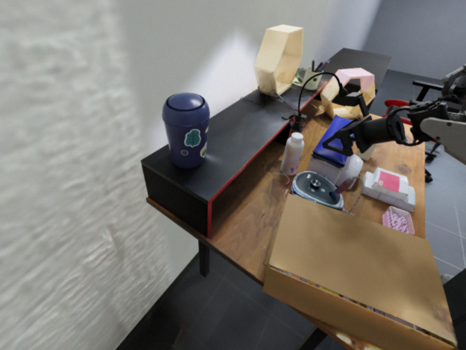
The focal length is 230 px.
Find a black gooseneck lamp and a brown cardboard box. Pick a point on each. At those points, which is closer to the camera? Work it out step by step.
Black gooseneck lamp: at (286, 116), depth: about 91.8 cm
Brown cardboard box: at (384, 263), depth: about 49.9 cm
Compare the depths: 49.9 < 91.8
Closer: brown cardboard box
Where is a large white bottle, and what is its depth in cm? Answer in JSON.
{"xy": [291, 147], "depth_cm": 80.8}
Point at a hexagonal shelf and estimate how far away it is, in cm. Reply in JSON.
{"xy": [286, 72], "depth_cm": 116.7}
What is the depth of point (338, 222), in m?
0.57
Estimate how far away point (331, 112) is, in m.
1.20
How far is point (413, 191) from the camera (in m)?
0.79
